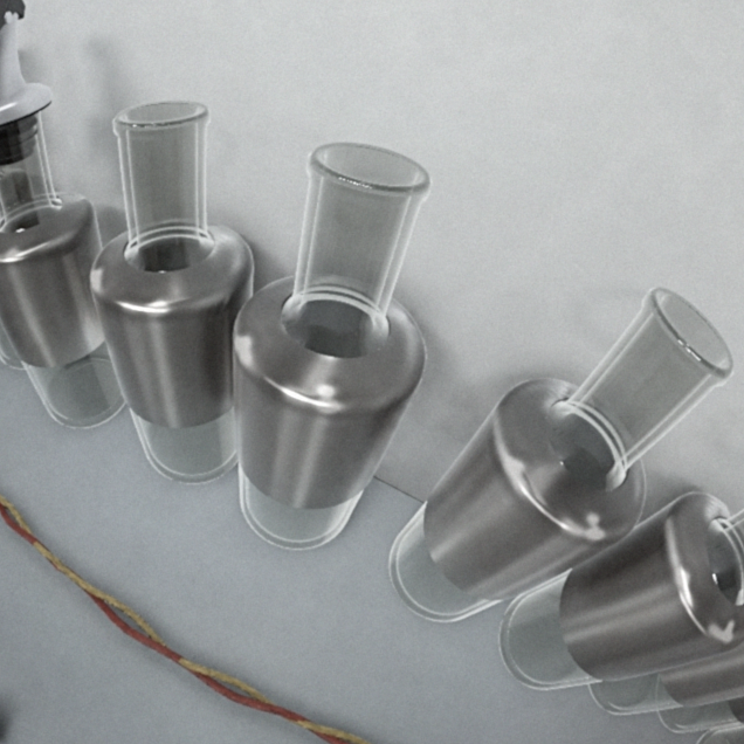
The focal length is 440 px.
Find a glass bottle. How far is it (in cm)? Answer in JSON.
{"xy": [315, 411], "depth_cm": 10.1}
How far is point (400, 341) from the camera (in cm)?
11.2
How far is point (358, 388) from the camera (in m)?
0.10
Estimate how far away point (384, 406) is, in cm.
10.4
